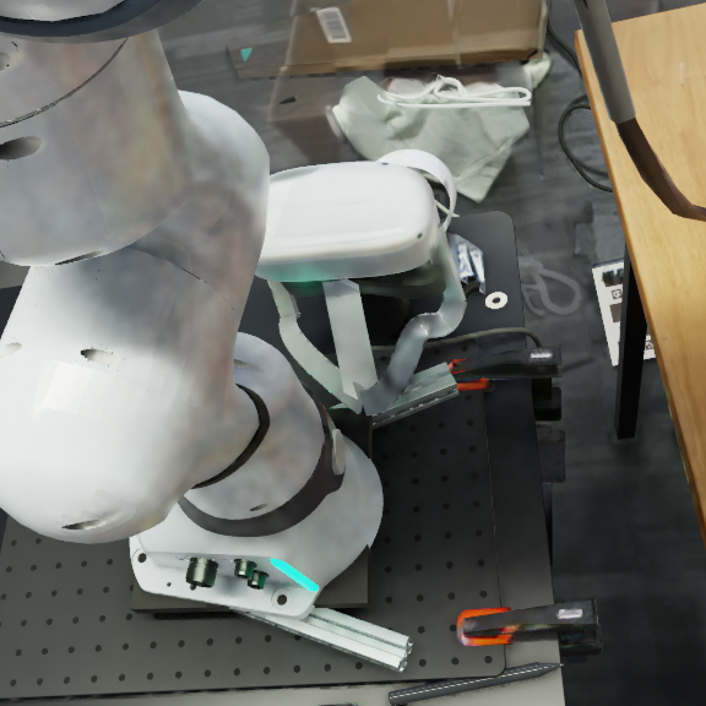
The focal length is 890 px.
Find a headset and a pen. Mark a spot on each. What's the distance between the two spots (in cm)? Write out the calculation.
Headset: at (354, 237), depth ≈ 67.0 cm
Pen: at (537, 668), depth ≈ 68.4 cm
Gap in the image plane ≈ 35.9 cm
Depth gap = 68.4 − 67.0 = 1.4 cm
Distance = √(gap in the image plane² + depth gap²) = √(35.9² + 1.4²) = 35.9 cm
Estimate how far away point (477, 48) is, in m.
2.135
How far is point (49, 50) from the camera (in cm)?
26.5
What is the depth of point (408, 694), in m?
0.698
